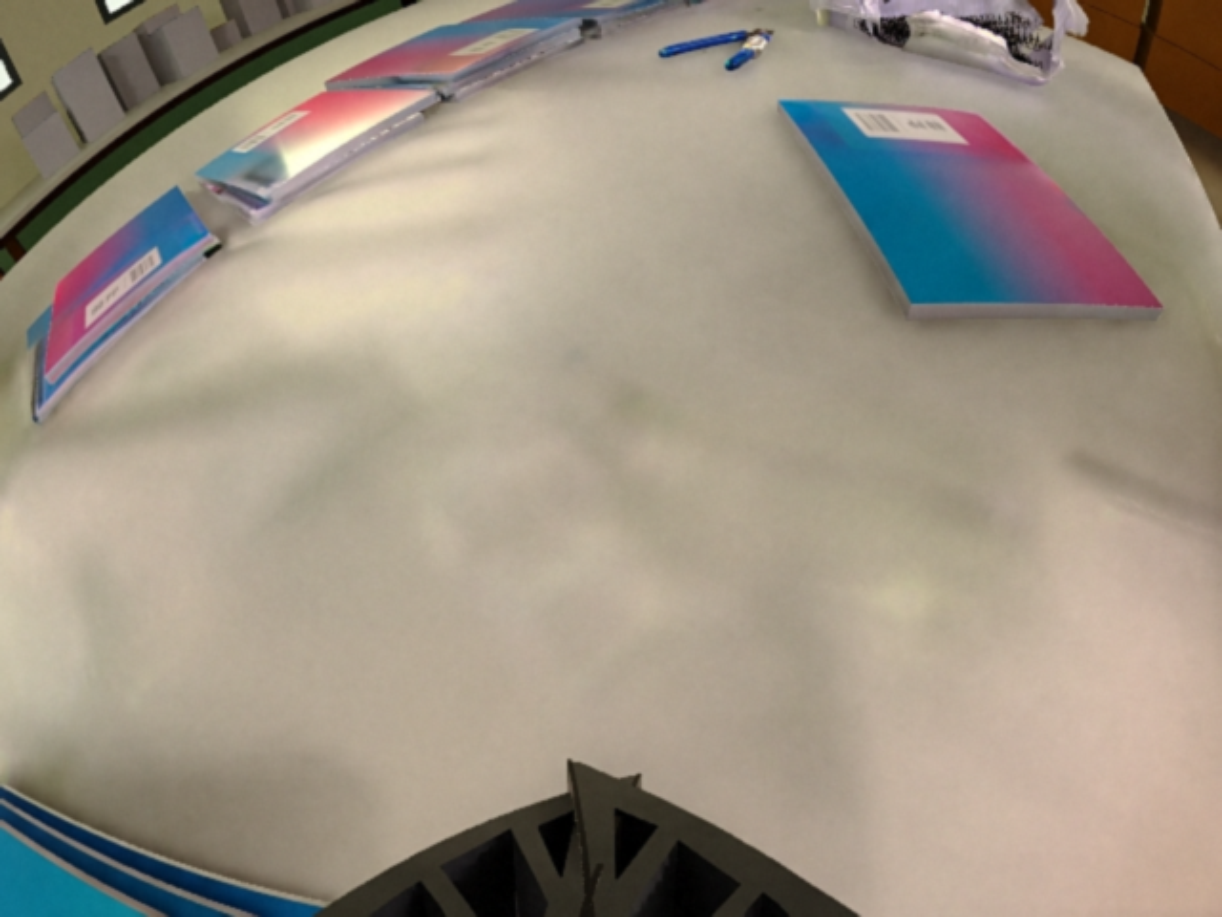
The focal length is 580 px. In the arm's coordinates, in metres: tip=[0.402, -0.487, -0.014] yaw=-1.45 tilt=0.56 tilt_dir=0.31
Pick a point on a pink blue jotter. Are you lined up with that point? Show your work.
Pink blue jotter: pixel (969, 220)
Going straight down, the gripper lands at: (630, 805)
Error right in the picture ≈ 0.154 m
Error up in the picture ≈ 0.201 m
Picture right, in the arm's axes = (cos(yaw), sin(yaw)) = (cos(-1.45), sin(-1.45)) = (0.121, -0.993)
Picture up, in the arm's axes = (-sin(yaw), cos(yaw)) = (0.993, 0.121)
Move = error right × picture right + error up × picture up = 0.154 × (0.121, -0.993) + 0.201 × (0.993, 0.121) = (0.218, -0.129) m
Goal = tip + move = (0.402, -0.487) + (0.218, -0.129) = (0.620, -0.616) m
Distance to move = √(0.218² + (-0.129)²) = 0.253 m
Lined up (within 0.02 m)? 0.253 ≥ 0.02, so no
